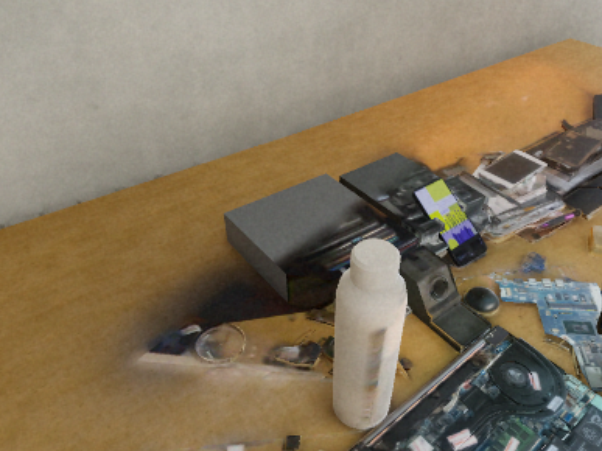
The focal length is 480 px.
Operator: Looking at this photo, what's the depth of the blue laptop motherboard seen at (562,304) in cm?
Robot: 72.8 cm.
Operator: Estimate how far from the lens the point at (400,111) is. Report lengths in cm.
Robot: 130.6 cm.
Operator: I'd like to know the distance between the white tall bottle seen at (364,352) and the dark soldering iron stand seen at (434,300). Report lengths in cm.
Robot: 26.2 cm.
Operator: depth from camera for the white tall bottle seen at (364,352)
Report lengths in cm.
Robot: 49.4 cm.
Operator: Is the point at (63,122) nearer the camera than the dark soldering iron stand seen at (434,300) is?
Robot: Nope.
Operator: which one closer to camera, the point at (204,311) or the point at (484,76)?
Robot: The point at (204,311).
Operator: If I drew a straight line from the point at (106,276) to the blue laptop motherboard seen at (562,304), how long would it be in cm?
Robot: 73.7 cm.
Operator: Report the depth value at the point at (483,296). Report lengths in cm.
Robot: 74.0 cm.
